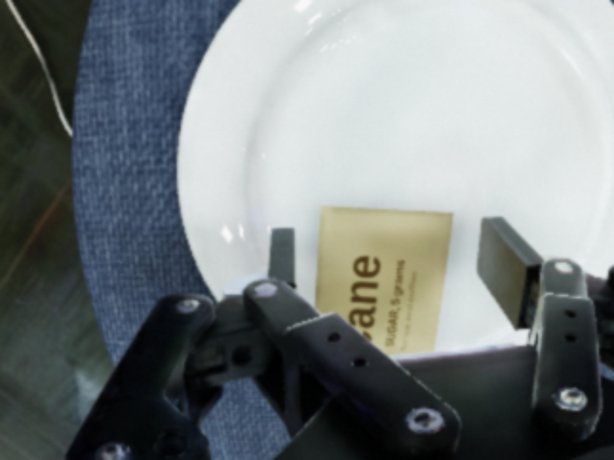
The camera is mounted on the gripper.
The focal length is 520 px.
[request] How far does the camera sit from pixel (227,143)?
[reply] 173 millimeters
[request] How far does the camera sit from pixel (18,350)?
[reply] 1064 millimeters
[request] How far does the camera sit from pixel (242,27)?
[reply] 160 millimeters
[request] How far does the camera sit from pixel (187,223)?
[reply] 187 millimeters
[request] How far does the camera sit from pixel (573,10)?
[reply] 157 millimeters
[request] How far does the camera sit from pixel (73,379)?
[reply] 1093 millimeters
